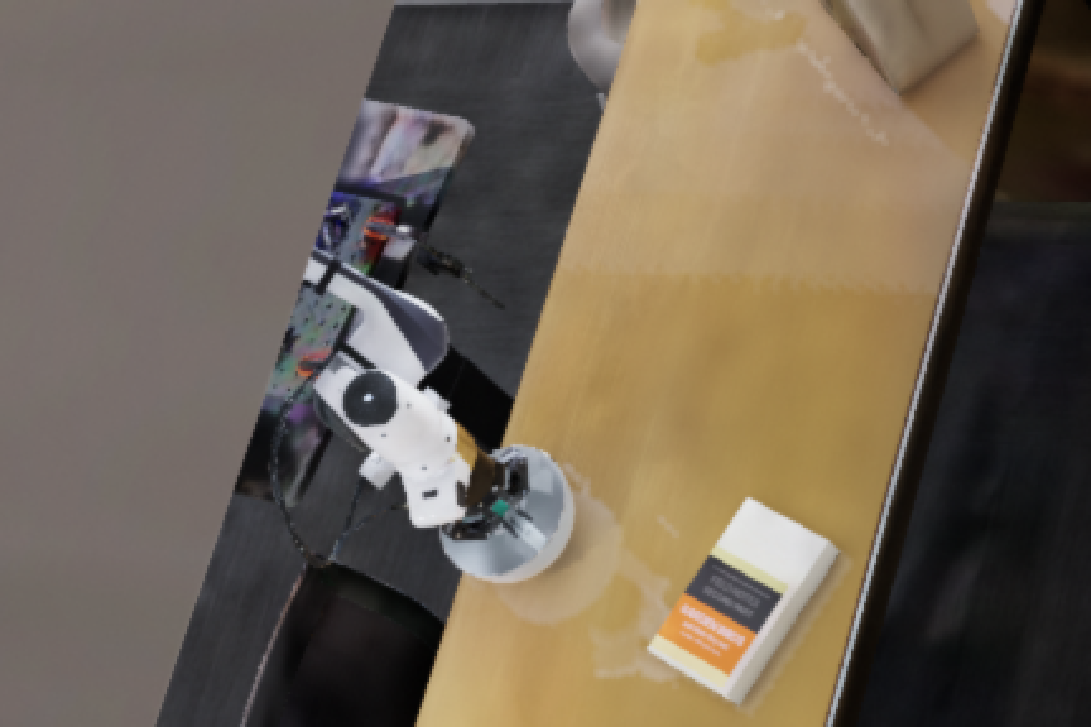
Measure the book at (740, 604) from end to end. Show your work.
Real size ≈ 21.9 cm
Opposite edges: (691, 678), (795, 522)
Size in the image = √((795 - 691)² + (678 - 522)²) = 187 px
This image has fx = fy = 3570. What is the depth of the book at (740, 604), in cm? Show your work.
Distance = focal length × real size / size in the image = 3570 × 21.9 / 187 = 418.1 cm
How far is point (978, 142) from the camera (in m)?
4.322
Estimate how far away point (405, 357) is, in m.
4.168
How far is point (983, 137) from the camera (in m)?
4.320
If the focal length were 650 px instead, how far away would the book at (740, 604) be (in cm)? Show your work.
Distance = focal length × real size / size in the image = 650 × 21.9 / 187 = 76.1 cm
